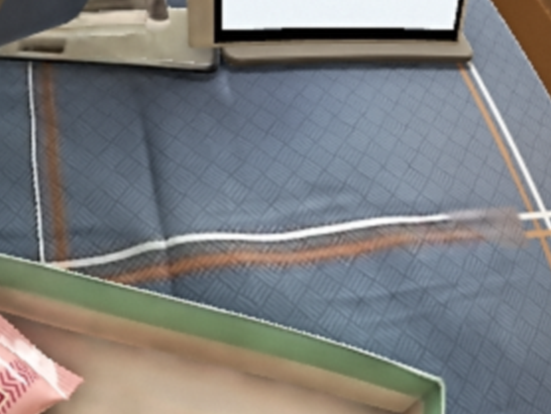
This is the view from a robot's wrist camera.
**How far does the surface at (337, 26) lie from the point of view of this shot (millimetres)? Leave out the unit.**
313

**Estimate the camera's range to the surface at (135, 302). I need it in millimetres. Leave out the unit.**
205

**How far does the camera sit from the surface at (522, 10) (millimetres)? Leave out the unit.**
1313

**Assess if the surface at (207, 16) is at a larger distance from the camera than the surface at (306, 363).**
Yes.

